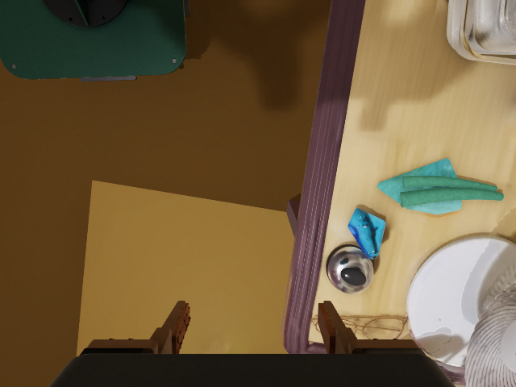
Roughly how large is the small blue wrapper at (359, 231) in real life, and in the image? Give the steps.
Physical size: about 5.7 cm
Edge pixels: (347, 225), (381, 242)
Size in pixels = sqrt((381 - 347)^2 + (242 - 225)^2) = 38 px
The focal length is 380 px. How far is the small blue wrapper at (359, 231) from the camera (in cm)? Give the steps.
Distance = focal length * physical size / size in pixels = 380 * 5.7 / 38 = 57.0 cm
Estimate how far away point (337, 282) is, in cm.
57.2
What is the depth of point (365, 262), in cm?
56.7
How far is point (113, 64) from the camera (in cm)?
101.9
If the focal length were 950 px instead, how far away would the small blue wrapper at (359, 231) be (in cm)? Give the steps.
Distance = focal length * physical size / size in pixels = 950 * 5.7 / 38 = 142.5 cm
